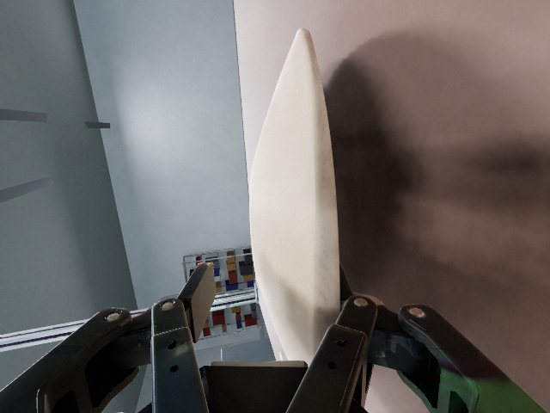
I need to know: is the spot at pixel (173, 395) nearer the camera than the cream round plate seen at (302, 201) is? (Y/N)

Y

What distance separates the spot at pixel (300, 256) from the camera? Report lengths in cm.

12.4 cm

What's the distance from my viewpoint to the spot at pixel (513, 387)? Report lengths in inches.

2.8 in

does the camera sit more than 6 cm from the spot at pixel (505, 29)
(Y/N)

Y

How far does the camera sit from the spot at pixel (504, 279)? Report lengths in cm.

13.2 cm

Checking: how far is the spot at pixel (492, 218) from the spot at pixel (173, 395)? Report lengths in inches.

5.9 in

